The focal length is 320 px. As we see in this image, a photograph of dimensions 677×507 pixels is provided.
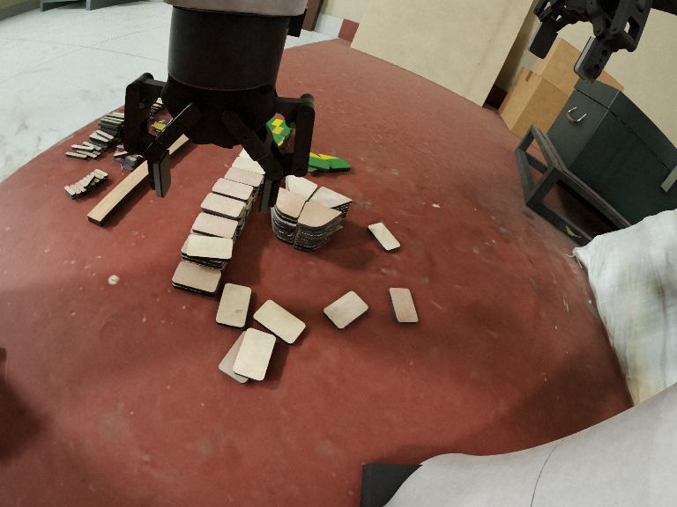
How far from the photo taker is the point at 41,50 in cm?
64.7

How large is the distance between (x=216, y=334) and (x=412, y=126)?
728 millimetres

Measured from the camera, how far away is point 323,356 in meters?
0.300

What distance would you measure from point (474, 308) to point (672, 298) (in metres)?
0.376

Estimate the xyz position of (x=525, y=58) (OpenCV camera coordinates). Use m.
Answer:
(0.985, -1.026, 1.248)

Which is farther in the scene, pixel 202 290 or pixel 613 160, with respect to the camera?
pixel 613 160

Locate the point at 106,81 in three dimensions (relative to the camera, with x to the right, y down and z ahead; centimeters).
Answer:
(-58.0, -43.0, 56.2)

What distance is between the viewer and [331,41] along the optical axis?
1340 mm

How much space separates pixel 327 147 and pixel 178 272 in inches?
14.79

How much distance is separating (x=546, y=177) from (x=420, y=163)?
0.327 meters

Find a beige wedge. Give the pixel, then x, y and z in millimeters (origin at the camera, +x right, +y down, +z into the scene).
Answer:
(317, 219), at (-23, -38, 358)

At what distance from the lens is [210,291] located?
0.296 m

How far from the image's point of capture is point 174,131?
7.48 inches

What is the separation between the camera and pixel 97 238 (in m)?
0.298

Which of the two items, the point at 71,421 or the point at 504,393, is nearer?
the point at 71,421

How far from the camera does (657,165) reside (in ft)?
1.630

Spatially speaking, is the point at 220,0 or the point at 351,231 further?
the point at 351,231

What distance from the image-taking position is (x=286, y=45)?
1.101 meters
